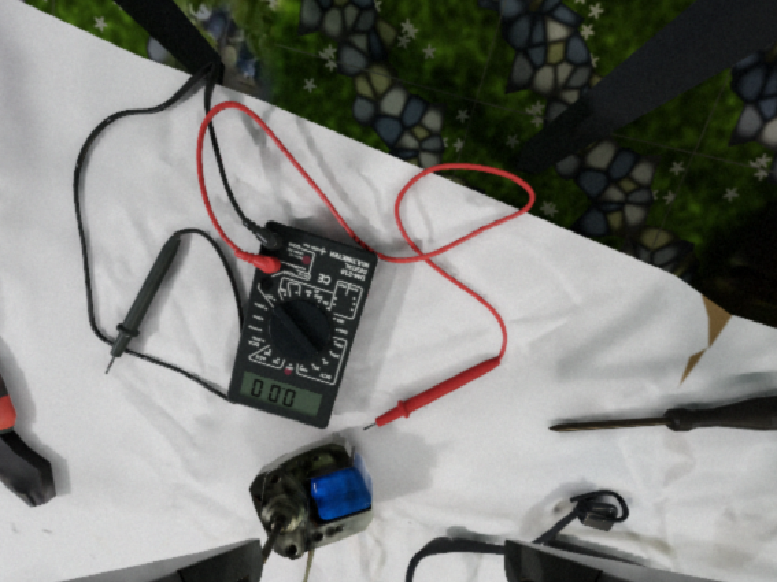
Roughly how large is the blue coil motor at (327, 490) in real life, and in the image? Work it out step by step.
Physical span ~ 7.7 cm
Opposite edges: (259, 519), (369, 473)
Span in the image = sqrt((369 - 259)**2 + (519 - 473)**2) = 119 px
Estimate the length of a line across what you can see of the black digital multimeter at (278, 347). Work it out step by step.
Physical span ~ 11.9 cm
Opposite edges: (260, 410), (312, 234)
Span in the image = sqrt((312 - 260)**2 + (410 - 234)**2) = 184 px
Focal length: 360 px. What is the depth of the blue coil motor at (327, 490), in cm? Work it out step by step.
Distance = focal length * physical span / span in the image = 360 * 7.7 / 119 = 23.3 cm
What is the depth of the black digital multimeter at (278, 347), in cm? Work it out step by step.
Distance = focal length * physical span / span in the image = 360 * 11.9 / 184 = 23.3 cm
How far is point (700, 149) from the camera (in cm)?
63.8
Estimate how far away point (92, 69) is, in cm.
21.5
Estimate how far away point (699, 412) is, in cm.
23.8
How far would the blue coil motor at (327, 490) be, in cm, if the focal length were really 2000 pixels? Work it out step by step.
Distance = focal length * physical span / span in the image = 2000 * 7.7 / 119 = 129.4 cm
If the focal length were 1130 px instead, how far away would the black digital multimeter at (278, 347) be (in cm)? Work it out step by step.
Distance = focal length * physical span / span in the image = 1130 * 11.9 / 184 = 73.1 cm
